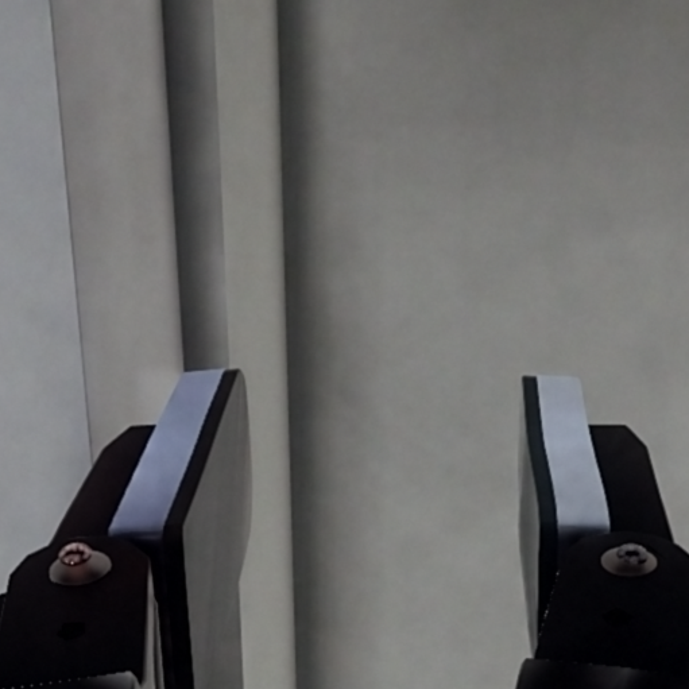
Operator: How far away from the viewer does the spot at (246, 57) sit? Roughly is fine.
Robot: 24 centimetres
Operator: Say the depth of the spot at (387, 668). Roughly is fine.
Robot: 35 centimetres
Operator: Could you figure out which of the spot at (28, 674) and the spot at (142, 448) is farther away?
Robot: the spot at (142, 448)
